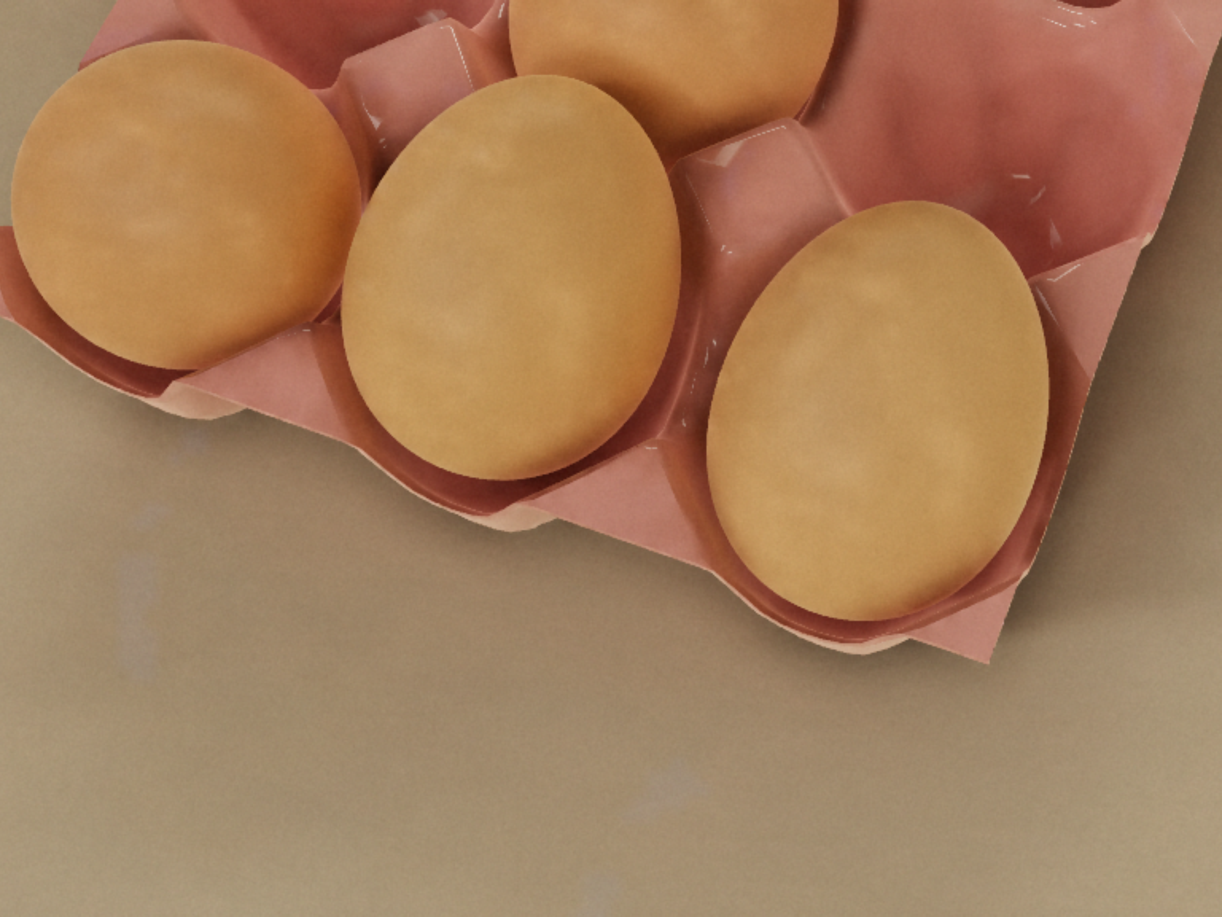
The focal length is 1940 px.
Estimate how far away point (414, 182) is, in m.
0.225
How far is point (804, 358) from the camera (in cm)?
21.6
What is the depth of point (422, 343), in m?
0.224
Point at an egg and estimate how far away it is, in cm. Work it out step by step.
Pixel: (544, 193)
Edge pixels: (451, 471), (580, 81)
Size in pixels = sqrt((580 - 451)^2 + (471 - 81)^2) = 411 px
Actual size ≈ 4.9 cm
Distance = focal length * actual size / size in pixels = 1940 * 4.9 / 411 = 23.1 cm
